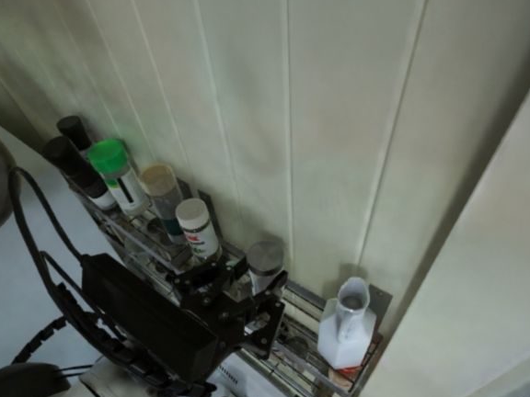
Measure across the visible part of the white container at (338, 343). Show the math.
True span ≈ 5.3 cm
Edge pixels: (322, 315), (372, 331)
Span in pixels = sqrt((372 - 322)^2 + (331 - 315)^2) = 52 px
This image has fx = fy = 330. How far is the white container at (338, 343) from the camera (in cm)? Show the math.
Depth = focal length * true span / span in pixels = 330 * 5.3 / 52 = 33.6 cm
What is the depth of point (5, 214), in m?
0.535
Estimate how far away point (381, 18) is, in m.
0.175
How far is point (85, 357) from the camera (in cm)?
109.8
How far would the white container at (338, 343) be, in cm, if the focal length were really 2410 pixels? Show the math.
Depth = focal length * true span / span in pixels = 2410 * 5.3 / 52 = 245.6 cm
